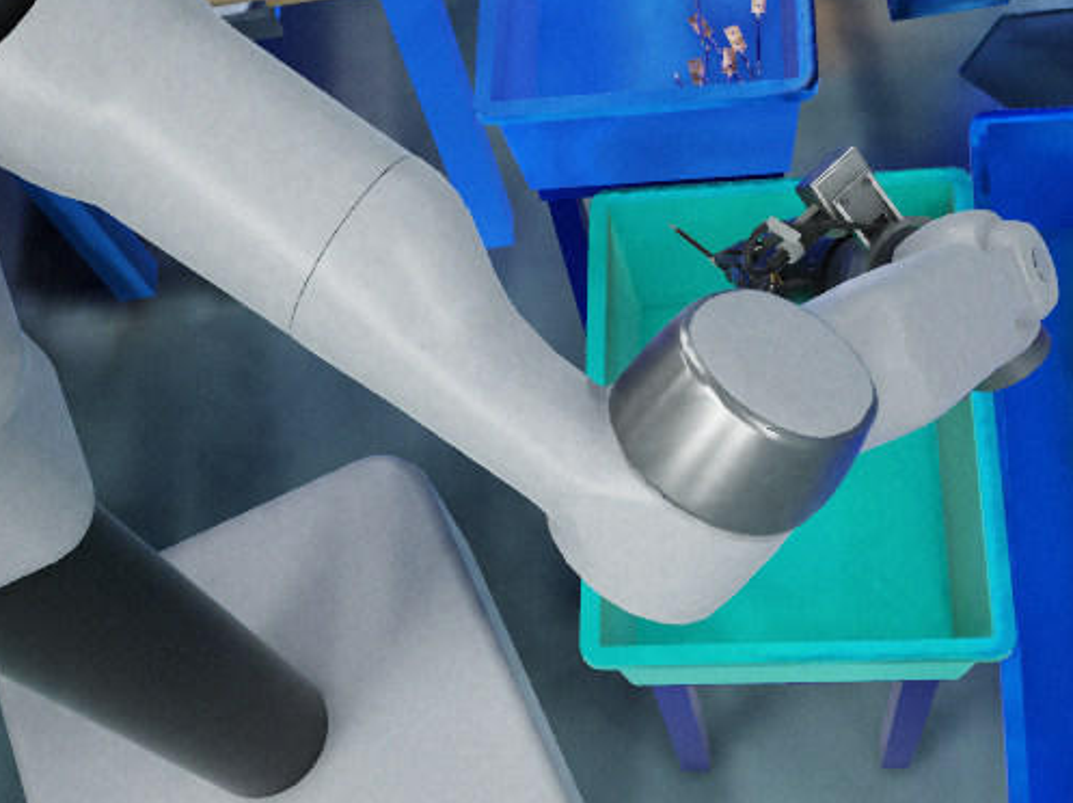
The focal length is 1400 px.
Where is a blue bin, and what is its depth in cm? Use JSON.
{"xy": [560, 76], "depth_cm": 141.5}
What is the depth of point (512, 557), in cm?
164.8
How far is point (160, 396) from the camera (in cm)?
179.8
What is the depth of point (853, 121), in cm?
180.9
